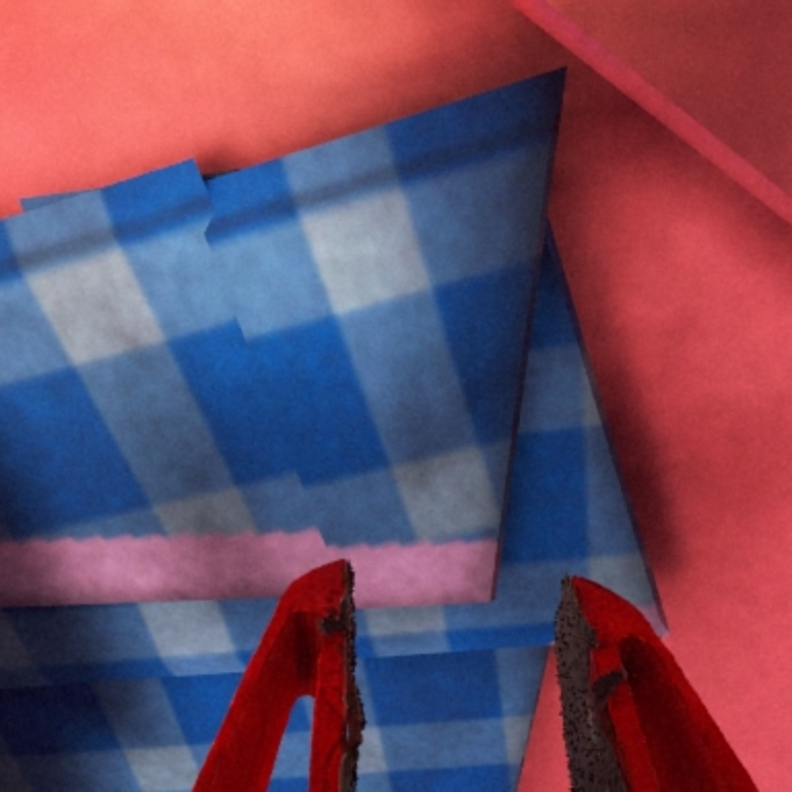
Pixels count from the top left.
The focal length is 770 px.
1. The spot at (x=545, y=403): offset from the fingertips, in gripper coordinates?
1.3 cm to the right, 1.9 cm up and 2.6 cm forward
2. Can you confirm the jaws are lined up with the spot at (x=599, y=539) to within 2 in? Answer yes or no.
yes
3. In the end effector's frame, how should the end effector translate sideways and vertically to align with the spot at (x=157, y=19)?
4.2 cm to the left and 7.2 cm up
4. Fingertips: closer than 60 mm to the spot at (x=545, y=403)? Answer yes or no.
yes
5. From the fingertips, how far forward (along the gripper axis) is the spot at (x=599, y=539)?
2.8 cm
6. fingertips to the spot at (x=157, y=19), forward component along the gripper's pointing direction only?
3.5 cm
